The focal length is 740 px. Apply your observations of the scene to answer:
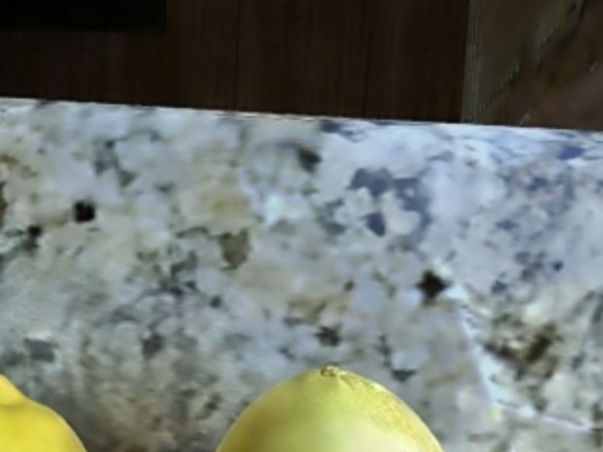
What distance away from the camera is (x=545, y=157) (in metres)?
0.20

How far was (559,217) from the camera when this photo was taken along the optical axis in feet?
0.65

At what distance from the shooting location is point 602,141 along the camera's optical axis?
204 mm

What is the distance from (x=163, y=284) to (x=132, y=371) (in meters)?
0.03

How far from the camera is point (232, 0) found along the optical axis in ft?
3.73

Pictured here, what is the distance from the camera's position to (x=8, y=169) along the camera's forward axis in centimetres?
20.1

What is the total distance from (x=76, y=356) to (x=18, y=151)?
0.06 meters

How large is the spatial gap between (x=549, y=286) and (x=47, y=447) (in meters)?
0.13

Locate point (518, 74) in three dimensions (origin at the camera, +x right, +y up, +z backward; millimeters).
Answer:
(214, 144, -761)

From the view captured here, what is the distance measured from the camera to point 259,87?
3.697ft

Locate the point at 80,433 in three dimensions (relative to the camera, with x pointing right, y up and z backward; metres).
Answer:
(-0.060, -0.057, -0.196)

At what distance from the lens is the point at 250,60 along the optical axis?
1.13 metres

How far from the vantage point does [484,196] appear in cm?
19.9

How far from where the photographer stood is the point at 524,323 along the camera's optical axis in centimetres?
19.6

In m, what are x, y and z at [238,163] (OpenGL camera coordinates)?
(-0.016, 0.015, -0.200)
